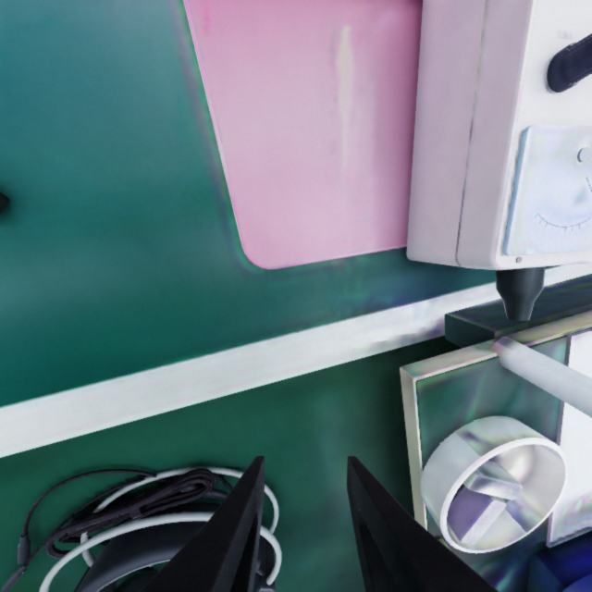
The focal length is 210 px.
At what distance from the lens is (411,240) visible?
0.162m

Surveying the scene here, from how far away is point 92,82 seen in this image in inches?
4.78

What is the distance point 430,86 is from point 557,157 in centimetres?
8.7

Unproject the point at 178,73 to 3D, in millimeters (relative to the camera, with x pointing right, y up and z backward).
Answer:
(-72, 135, -126)

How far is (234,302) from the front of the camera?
6.37 inches

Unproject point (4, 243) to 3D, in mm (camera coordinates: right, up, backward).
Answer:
(-186, 33, -132)

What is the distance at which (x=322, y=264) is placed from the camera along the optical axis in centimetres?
16.5

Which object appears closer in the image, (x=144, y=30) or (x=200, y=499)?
(x=144, y=30)

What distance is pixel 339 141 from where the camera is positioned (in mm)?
146

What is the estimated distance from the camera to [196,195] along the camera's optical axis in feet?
0.466

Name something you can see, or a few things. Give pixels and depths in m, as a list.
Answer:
- round white ring (497,435): 0.127 m
- white curved tube (553,379): 0.112 m
- black headset (154,510): 0.178 m

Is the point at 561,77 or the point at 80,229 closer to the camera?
the point at 561,77

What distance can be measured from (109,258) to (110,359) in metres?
0.076

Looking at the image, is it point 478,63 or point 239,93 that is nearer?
point 478,63

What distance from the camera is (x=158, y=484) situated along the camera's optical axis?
0.622ft

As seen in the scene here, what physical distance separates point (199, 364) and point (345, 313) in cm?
12.7

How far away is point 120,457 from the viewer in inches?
7.02

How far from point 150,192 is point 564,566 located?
0.445 m
